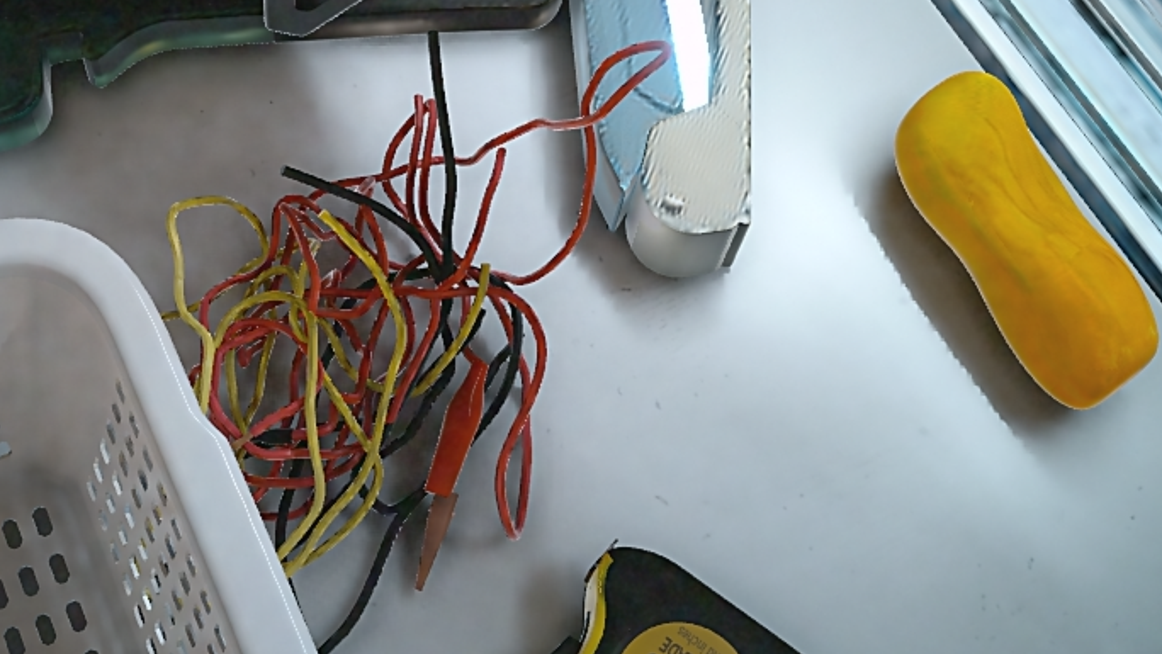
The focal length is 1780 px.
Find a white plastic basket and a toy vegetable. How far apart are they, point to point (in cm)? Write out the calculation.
White plastic basket: pixel (72, 362), depth ≈ 50.2 cm
Toy vegetable: pixel (1105, 313), depth ≈ 55.0 cm
Gap across the image ≈ 30.8 cm
Depth gap = 55.0 - 50.2 = 4.8 cm
Distance = √(gap across the image² + depth gap²) = √(30.8² + 4.8²) = 31.2 cm
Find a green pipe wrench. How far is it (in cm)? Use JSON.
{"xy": [26, 19], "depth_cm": 60.6}
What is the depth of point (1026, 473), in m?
0.57
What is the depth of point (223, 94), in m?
0.62
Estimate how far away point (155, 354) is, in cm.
46.3
